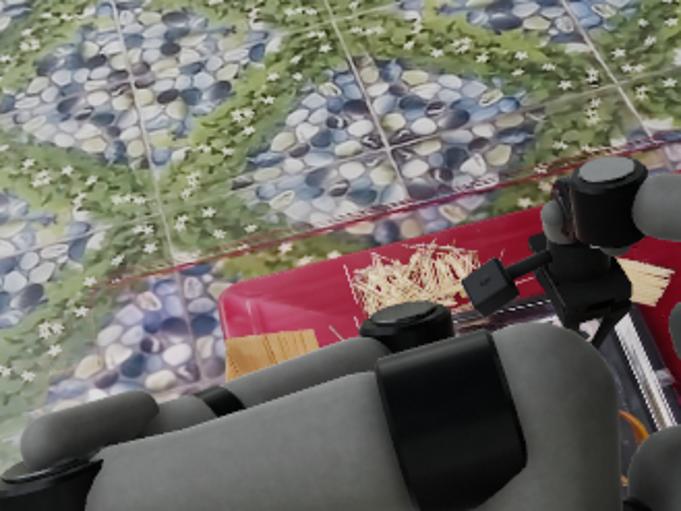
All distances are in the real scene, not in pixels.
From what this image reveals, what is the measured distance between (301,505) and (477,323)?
0.775 m

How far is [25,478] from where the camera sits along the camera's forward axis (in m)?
0.751

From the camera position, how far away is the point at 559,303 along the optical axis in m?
1.337

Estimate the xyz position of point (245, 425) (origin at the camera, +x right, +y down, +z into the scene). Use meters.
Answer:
(-0.049, 0.088, 0.728)

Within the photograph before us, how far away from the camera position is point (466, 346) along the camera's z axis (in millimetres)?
714

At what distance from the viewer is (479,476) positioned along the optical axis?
698 mm

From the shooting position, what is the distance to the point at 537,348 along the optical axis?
0.704 m

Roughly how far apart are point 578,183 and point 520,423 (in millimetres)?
520

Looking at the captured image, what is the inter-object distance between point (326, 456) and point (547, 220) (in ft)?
1.946

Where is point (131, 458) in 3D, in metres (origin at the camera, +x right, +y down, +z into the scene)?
(-0.111, 0.108, 0.745)

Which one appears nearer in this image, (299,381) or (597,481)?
(597,481)

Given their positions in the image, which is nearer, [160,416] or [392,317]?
[160,416]

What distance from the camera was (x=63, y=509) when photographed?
0.739 meters

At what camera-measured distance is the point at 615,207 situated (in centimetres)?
116.8

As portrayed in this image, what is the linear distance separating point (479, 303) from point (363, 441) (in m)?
0.634

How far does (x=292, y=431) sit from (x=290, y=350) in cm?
71.3

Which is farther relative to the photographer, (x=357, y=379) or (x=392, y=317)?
(x=392, y=317)

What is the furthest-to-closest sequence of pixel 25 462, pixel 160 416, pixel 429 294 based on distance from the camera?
pixel 429 294, pixel 160 416, pixel 25 462

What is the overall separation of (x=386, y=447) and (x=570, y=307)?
64.1 centimetres

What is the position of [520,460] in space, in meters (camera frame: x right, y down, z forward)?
(0.087, 0.100, 0.695)

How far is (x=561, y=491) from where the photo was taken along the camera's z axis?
698 millimetres

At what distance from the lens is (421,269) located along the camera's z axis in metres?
1.546

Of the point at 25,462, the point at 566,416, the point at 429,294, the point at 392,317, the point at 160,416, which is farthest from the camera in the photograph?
the point at 429,294
